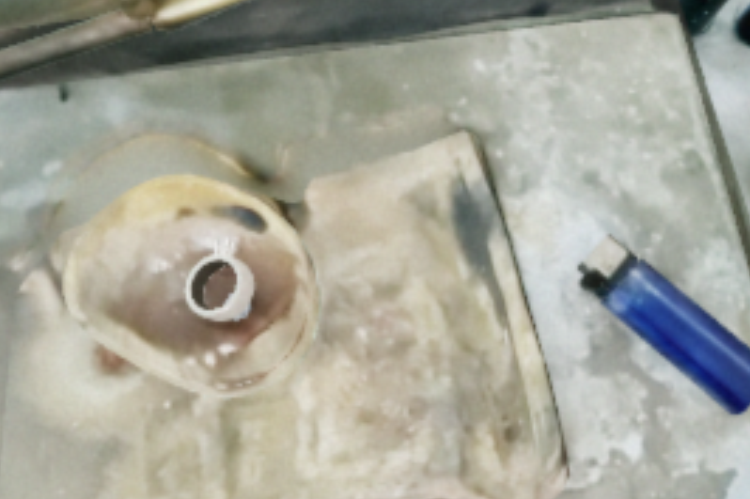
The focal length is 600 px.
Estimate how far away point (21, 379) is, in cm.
22.0
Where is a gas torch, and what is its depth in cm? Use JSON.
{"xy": [198, 1], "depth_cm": 22.5}
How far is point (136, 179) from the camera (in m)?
0.261
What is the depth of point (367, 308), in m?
0.214
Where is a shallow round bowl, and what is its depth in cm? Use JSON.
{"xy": [131, 243], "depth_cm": 21.6}
